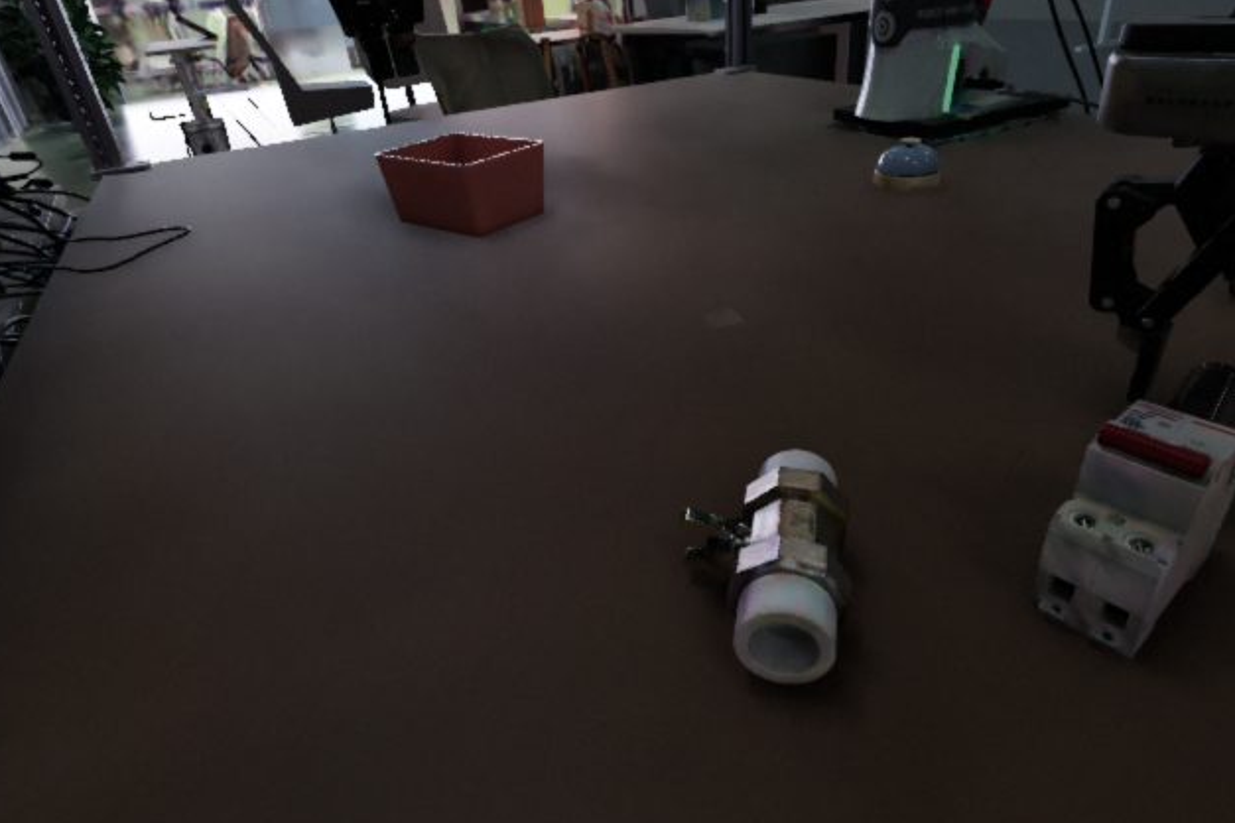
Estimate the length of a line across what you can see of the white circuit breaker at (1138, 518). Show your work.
Physical span ≈ 8.5 cm
Opposite edges: (1083, 633), (1189, 415)
Apparent span = √((1189 - 1083)² + (633 - 415)²) = 242 px
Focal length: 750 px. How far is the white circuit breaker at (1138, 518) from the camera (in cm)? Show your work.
Depth = focal length × physical span / apparent span = 750 × 8.5 / 242 = 26.3 cm
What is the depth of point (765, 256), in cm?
62.2
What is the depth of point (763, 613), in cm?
24.0
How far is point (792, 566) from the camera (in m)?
0.25
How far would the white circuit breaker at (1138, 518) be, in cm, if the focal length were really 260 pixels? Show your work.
Depth = focal length × physical span / apparent span = 260 × 8.5 / 242 = 9.1 cm
